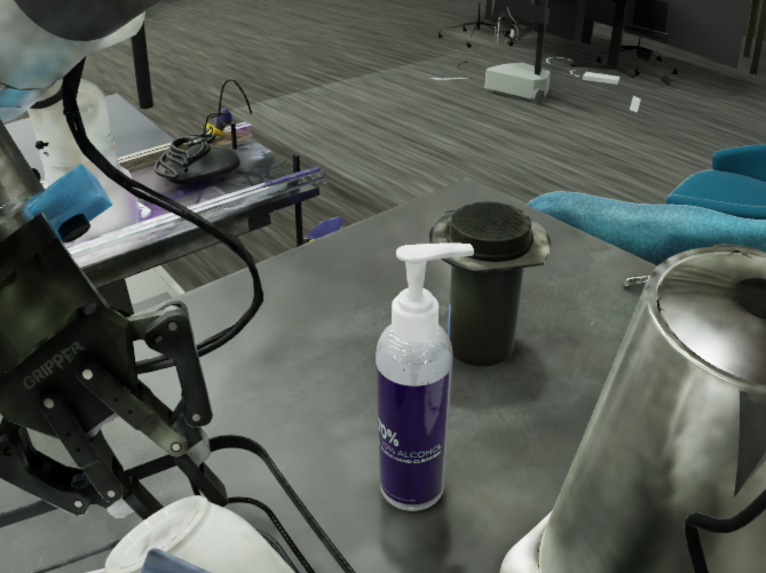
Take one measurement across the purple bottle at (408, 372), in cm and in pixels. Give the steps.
True size ≈ 4.6 cm
Edges: (375, 369), (451, 378)
Size in the image = √((451 - 375)² + (378 - 369)²) = 77 px
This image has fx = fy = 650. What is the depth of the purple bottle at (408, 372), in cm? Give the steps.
Distance from the camera = focal length · true size / size in the image = 650 · 4.6 / 77 = 38.8 cm
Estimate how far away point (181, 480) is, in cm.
44.3
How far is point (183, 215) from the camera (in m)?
0.397
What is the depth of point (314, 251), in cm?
74.3
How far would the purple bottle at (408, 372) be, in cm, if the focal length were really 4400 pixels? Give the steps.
Distance from the camera = focal length · true size / size in the image = 4400 · 4.6 / 77 = 262.9 cm
